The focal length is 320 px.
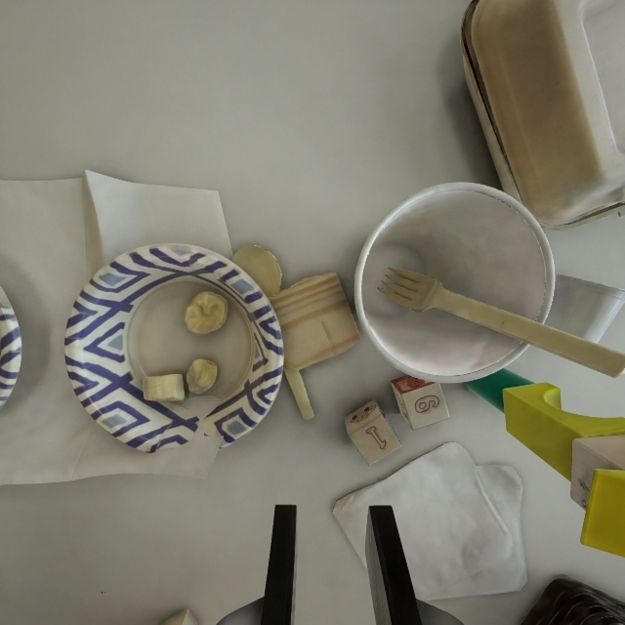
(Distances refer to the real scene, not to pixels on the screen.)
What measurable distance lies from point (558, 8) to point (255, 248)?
0.212m

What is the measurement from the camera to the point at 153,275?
230mm

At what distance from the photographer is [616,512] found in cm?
11.1

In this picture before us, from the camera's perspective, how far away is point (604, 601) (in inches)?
10.89

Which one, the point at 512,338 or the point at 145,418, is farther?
the point at 145,418

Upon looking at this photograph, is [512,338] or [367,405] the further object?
[367,405]

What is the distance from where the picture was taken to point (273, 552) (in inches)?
3.33

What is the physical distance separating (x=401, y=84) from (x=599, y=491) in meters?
0.265

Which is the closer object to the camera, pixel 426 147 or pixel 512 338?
pixel 512 338

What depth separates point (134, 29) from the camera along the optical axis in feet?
0.757

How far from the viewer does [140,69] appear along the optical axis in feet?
0.768

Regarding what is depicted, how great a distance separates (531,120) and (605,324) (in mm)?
146

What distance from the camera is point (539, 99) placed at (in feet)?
0.587

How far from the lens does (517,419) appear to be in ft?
0.633

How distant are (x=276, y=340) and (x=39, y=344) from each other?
19.6 centimetres

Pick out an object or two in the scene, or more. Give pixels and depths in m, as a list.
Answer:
- letter block (369,436): 0.239 m
- white napkin (504,497): 0.278 m
- wooden fork (432,285): 0.208 m

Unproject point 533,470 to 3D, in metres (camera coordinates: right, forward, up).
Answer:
(0.191, 0.278, -0.136)

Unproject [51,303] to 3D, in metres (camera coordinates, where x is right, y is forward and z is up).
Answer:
(-0.204, 0.251, 0.007)
